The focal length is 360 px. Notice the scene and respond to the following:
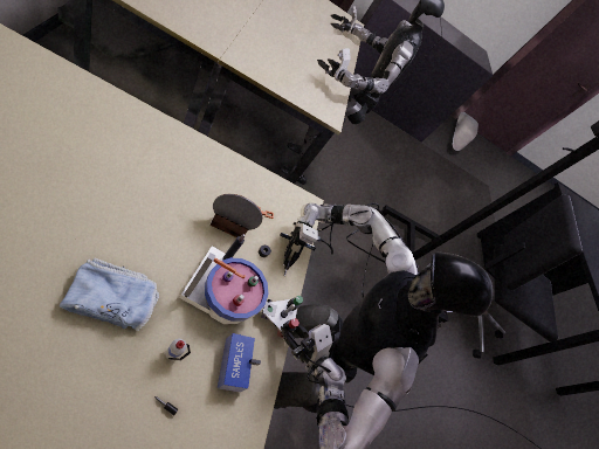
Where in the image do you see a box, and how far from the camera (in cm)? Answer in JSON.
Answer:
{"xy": [236, 353], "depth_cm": 85.0}

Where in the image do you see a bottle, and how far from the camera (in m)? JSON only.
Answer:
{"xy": [181, 344], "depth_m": 0.767}

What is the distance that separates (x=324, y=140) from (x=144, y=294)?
1.122 metres

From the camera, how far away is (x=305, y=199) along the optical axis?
1.296 m

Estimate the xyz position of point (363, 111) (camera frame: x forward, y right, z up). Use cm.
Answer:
(202.7, 35.8, 63.3)

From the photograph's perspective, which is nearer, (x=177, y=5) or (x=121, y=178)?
(x=121, y=178)

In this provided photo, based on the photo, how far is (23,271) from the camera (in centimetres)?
77.9

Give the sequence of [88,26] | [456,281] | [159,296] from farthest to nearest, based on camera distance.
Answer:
[88,26] > [159,296] > [456,281]

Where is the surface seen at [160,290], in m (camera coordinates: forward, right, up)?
(0.895, -0.343, -0.164)

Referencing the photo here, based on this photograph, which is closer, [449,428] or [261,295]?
[261,295]

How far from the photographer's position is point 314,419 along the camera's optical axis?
1694mm

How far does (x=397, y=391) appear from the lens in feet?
2.361

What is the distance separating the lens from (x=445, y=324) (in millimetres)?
2426

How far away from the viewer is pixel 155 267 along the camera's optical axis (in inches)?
36.12

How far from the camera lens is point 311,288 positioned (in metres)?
2.065

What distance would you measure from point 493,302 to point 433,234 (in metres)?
0.615

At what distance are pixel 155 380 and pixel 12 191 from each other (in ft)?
1.825

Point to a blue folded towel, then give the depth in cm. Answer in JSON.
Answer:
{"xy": [122, 301], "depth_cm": 80.5}

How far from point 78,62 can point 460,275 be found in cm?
181.4

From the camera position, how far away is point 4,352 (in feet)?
2.287

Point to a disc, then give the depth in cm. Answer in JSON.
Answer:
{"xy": [250, 216], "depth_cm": 102.3}
